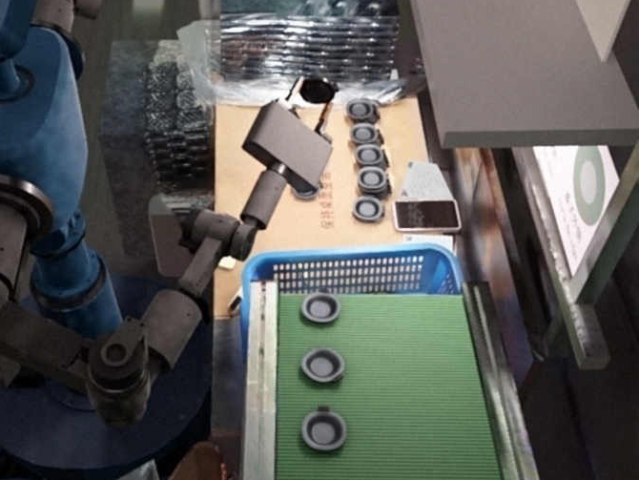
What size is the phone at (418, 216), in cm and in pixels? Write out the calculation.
Actual size ~ 13.4 cm
Endpoints: (393, 216), (458, 216)
Apparent size = 458 - 393 = 65 px
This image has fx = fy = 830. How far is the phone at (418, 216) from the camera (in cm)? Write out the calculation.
Distance from the camera = focal length * actual size / apparent size = 830 * 13.4 / 65 = 171.1 cm
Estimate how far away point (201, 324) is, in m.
2.095
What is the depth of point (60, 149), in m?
1.329
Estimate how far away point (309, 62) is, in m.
1.910
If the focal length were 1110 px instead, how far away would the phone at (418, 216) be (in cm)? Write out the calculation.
Distance from the camera = focal length * actual size / apparent size = 1110 * 13.4 / 65 = 228.8 cm
